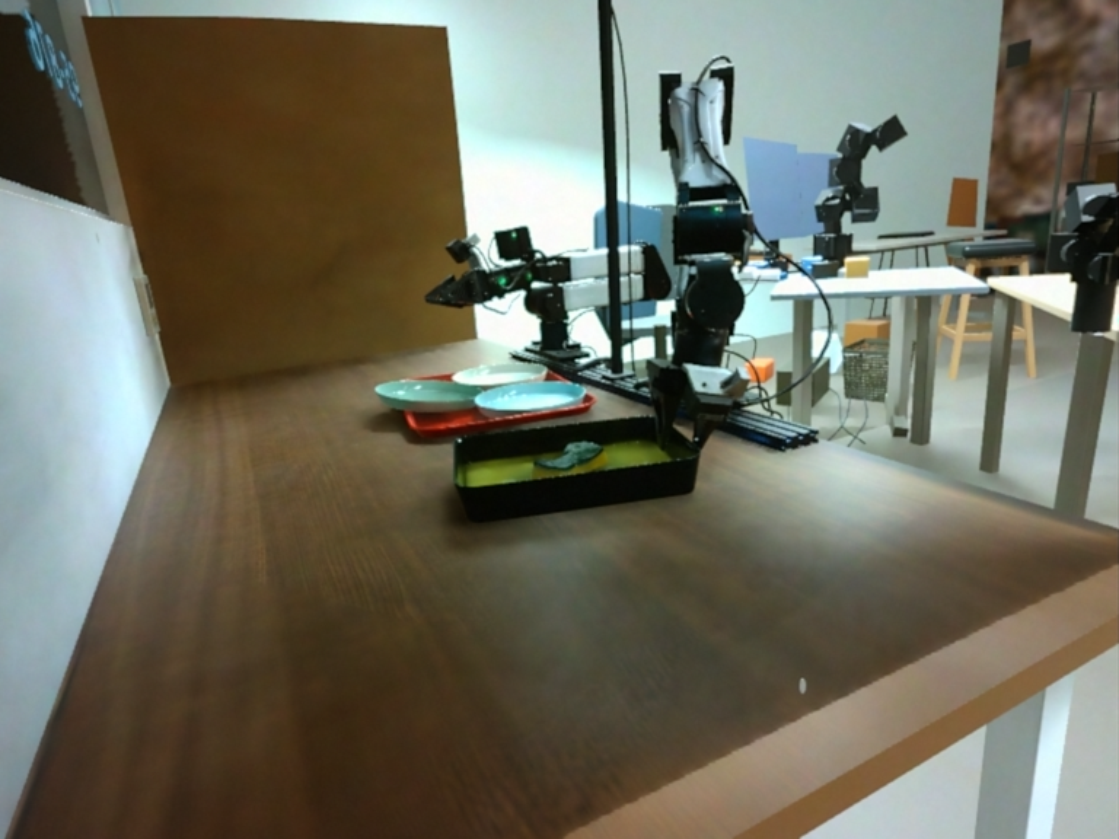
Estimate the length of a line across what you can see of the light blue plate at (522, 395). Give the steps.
Real size ≈ 19.0 cm
Opposite edges: (476, 406), (584, 389)
Size in the image = √((584 − 476)² + (406 − 389)²) = 109 px
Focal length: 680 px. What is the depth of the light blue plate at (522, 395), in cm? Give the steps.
Distance from the camera = focal length × real size / size in the image = 680 × 19.0 / 109 = 118.5 cm
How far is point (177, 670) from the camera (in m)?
0.496
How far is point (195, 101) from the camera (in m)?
1.523
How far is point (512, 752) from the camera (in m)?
0.392
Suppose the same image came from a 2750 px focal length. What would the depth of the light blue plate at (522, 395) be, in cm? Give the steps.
Distance from the camera = focal length × real size / size in the image = 2750 × 19.0 / 109 = 479.4 cm
